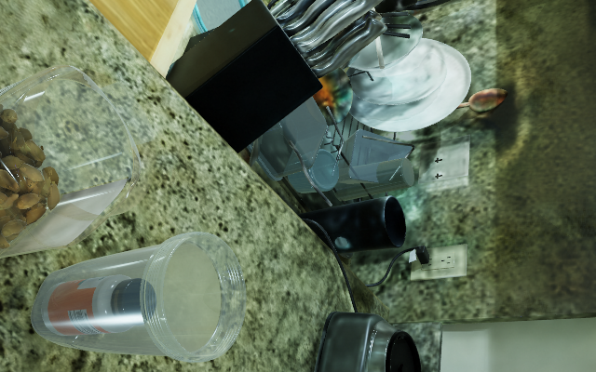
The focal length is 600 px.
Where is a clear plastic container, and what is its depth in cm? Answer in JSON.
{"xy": [121, 290], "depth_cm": 46.8}
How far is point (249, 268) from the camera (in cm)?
83.2
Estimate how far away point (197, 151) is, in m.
0.78
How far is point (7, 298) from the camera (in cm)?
53.4
